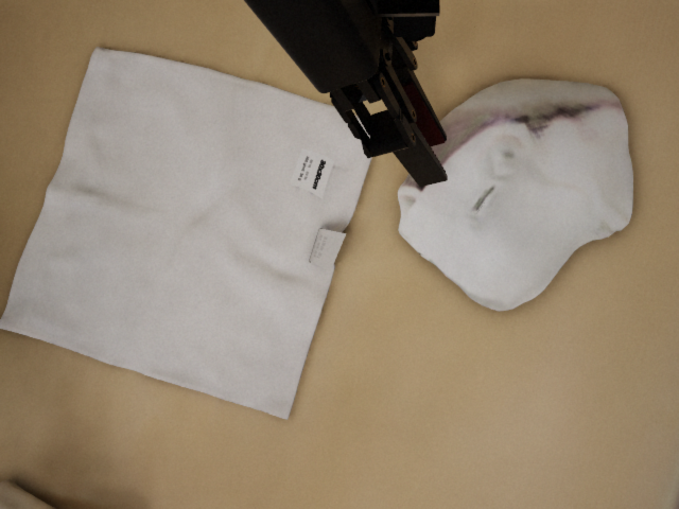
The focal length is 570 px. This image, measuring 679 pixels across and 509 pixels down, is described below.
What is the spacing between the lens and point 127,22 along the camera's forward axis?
582 mm

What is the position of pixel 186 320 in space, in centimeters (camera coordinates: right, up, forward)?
(-15.0, -6.5, 56.4)

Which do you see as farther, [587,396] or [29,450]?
[29,450]

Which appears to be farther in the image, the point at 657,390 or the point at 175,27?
the point at 175,27

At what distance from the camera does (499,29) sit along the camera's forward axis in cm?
54.6

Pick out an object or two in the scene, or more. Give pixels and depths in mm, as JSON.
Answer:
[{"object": "crumpled white cloth", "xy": [506, 191], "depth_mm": 506}, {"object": "flat white towel", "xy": [239, 196], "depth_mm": 558}]

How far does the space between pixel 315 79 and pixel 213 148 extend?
258 mm

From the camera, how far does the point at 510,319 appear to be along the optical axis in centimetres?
53.8

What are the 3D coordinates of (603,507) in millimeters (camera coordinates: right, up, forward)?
(241, -231, 525)

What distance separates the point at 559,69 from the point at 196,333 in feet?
1.407

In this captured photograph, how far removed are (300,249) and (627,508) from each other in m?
0.382

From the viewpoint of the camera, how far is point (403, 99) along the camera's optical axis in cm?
36.0

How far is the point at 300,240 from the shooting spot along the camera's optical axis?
0.552 metres

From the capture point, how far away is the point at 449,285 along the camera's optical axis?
54.4 cm

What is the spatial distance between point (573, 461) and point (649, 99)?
0.342 m

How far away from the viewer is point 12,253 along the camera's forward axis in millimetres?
586

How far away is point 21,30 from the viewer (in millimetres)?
592
